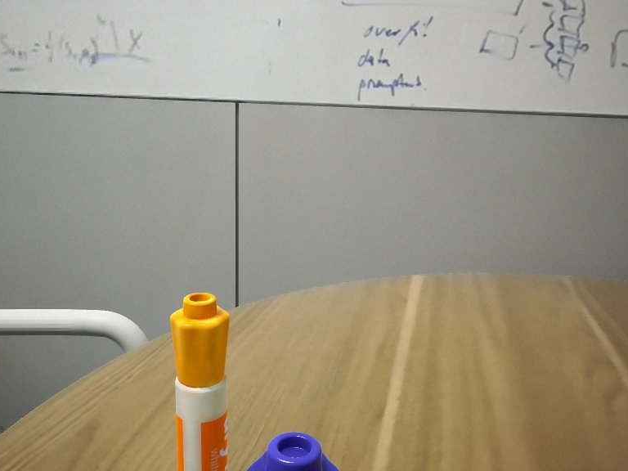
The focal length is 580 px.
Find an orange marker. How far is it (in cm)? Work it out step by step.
Location: (204, 454)
Opposite edges: (175, 422), (227, 422)
Span in pixels = 227 − 175 = 52 px
Real span ≈ 1.7 cm
Distance from the camera = focal length × real span ÷ span in pixels = 580 × 1.7 ÷ 52 = 19.0 cm
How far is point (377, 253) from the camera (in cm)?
109.6
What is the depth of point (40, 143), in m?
1.306
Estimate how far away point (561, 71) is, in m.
0.920
